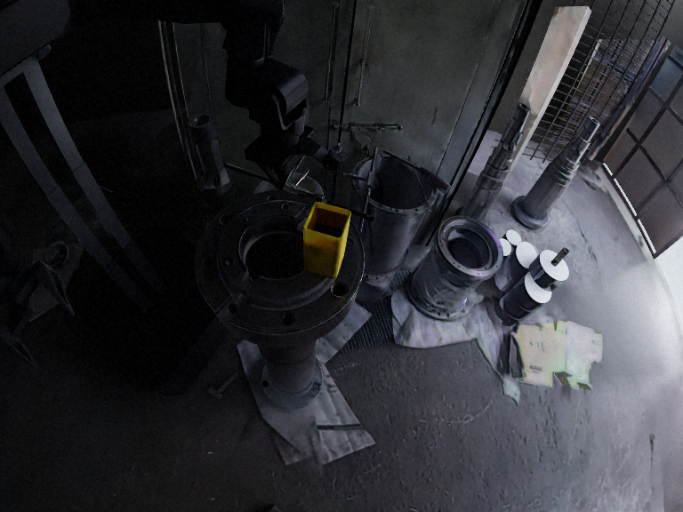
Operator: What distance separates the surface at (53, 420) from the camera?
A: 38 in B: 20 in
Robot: A: 38 in
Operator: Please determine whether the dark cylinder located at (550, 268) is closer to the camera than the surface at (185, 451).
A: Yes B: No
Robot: B: No
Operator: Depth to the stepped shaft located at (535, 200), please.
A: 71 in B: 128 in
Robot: A: 71 in
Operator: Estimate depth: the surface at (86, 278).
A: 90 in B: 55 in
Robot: B: 55 in
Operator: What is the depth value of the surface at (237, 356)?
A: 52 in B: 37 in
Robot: A: 52 in
